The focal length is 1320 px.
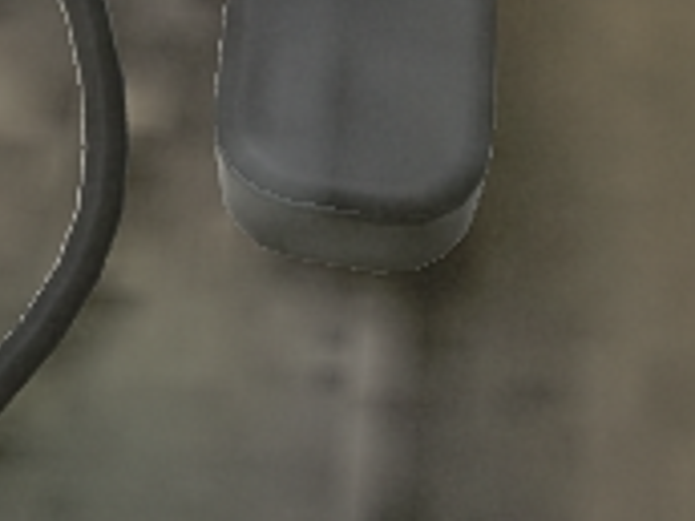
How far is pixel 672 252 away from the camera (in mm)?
187

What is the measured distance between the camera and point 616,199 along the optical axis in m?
0.189

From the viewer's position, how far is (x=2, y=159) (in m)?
0.189

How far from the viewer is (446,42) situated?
16.9 centimetres

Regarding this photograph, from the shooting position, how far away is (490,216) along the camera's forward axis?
0.617ft

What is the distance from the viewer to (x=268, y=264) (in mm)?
185

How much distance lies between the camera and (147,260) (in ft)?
0.606

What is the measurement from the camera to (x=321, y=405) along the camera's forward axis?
17.9cm
